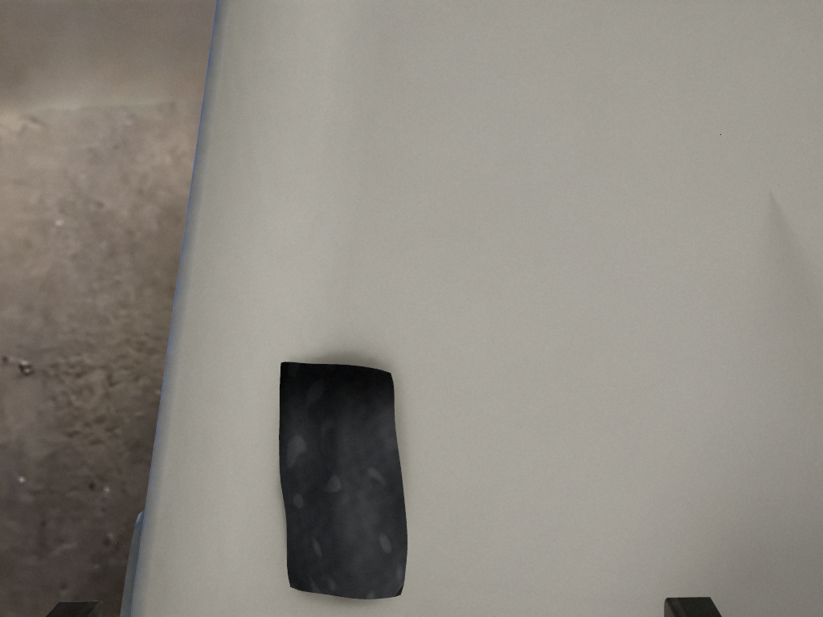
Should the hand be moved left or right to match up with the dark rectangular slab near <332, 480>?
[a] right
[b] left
[b] left

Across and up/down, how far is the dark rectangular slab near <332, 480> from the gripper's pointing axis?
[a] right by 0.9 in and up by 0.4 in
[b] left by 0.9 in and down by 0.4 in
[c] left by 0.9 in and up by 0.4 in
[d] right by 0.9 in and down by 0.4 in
[b] left by 0.9 in and down by 0.4 in

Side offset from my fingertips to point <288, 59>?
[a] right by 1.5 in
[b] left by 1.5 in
[b] left by 1.5 in

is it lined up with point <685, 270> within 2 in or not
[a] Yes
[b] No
[b] No

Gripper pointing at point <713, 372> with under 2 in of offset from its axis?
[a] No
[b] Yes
[a] No

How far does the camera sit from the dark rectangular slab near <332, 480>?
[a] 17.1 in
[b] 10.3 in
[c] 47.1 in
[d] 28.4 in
[b] 10.3 in

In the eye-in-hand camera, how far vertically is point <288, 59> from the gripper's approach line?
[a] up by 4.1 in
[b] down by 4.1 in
[a] up by 4.1 in

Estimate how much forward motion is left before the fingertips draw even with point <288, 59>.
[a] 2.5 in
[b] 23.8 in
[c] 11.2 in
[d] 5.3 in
[d] 5.3 in

